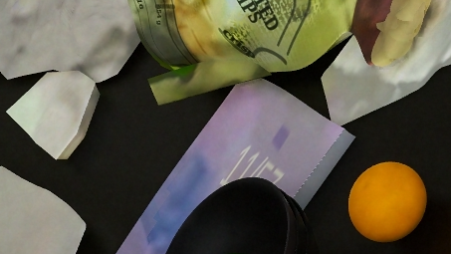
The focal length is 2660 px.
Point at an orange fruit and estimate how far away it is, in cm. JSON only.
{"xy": [381, 208], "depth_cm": 242.2}
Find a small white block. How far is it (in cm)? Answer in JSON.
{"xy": [54, 112], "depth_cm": 298.6}
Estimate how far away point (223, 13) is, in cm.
272.5
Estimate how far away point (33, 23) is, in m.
3.11
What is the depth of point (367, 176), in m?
2.44
